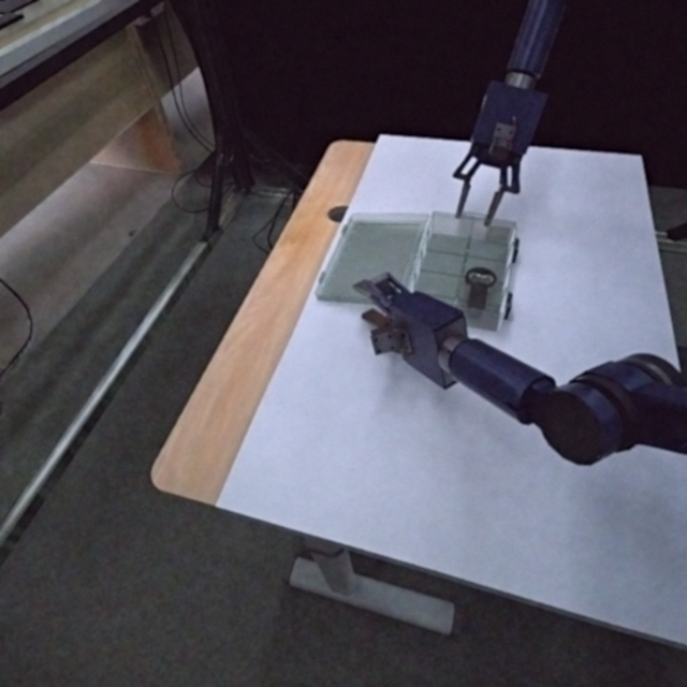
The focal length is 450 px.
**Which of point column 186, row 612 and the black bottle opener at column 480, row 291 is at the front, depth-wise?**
The black bottle opener at column 480, row 291

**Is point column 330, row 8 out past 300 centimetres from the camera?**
No

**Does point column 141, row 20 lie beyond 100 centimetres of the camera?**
Yes

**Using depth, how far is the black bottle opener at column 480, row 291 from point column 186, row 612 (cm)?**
About 97 centimetres

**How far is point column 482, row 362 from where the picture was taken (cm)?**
About 41 centimetres

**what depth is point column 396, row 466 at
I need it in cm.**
About 51 centimetres

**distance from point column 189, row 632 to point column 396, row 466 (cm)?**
About 82 centimetres

